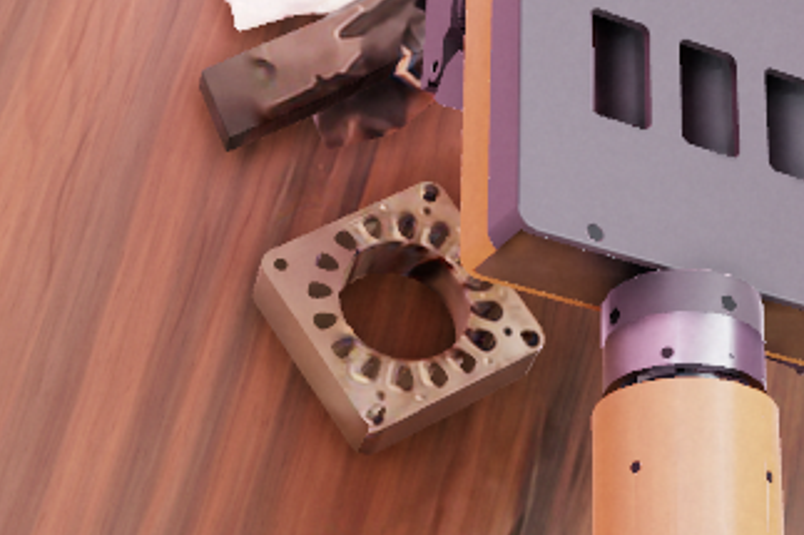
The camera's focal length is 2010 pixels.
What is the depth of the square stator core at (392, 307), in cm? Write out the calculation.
Real size: about 7.8 cm
Opposite edges: (335, 221), (460, 408)
Size in the image = sqrt((460 - 335)^2 + (408 - 221)^2) = 225 px
Distance = focal length * real size / size in the image = 2010 * 7.8 / 225 = 69.7 cm
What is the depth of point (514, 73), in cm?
54.8
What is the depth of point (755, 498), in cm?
52.2
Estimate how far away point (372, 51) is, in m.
0.745
